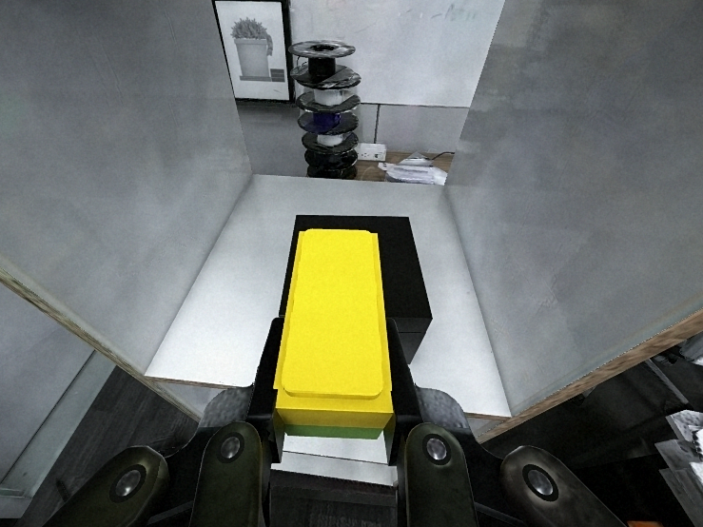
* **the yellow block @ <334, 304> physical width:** 3.2 cm
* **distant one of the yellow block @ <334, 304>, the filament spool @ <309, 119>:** The filament spool
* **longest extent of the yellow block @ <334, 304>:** 6.3 cm
